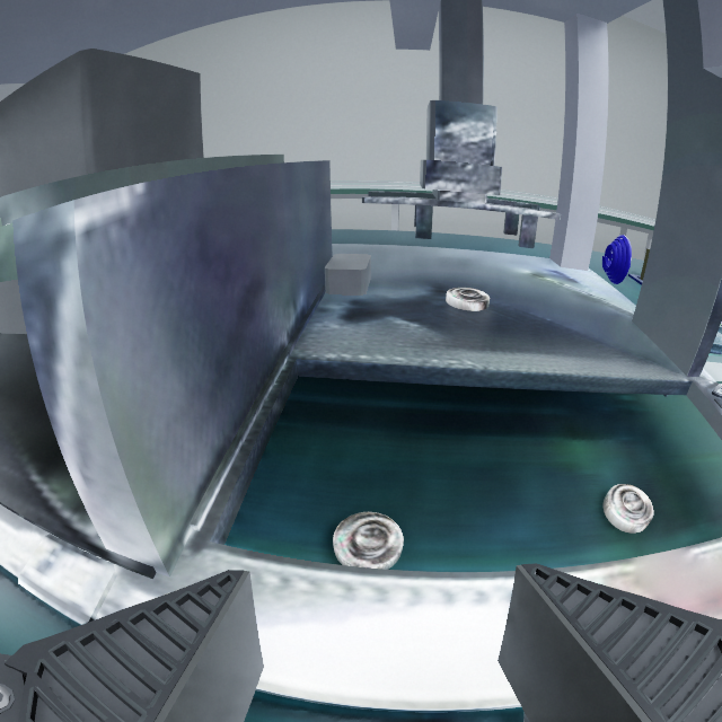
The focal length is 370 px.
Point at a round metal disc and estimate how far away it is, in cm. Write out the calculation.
Position in the image: (477, 302)
Edge pixels: (446, 296), (489, 301)
Span in the image = √((489 - 446)² + (301 - 296)²) = 43 px
Actual span ≈ 3.4 cm
Depth = focal length · actual span / span in the image = 370 · 3.4 / 43 = 29.3 cm
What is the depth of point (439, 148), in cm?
31.3
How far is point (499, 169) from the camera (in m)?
0.310
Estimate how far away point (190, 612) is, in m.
0.047
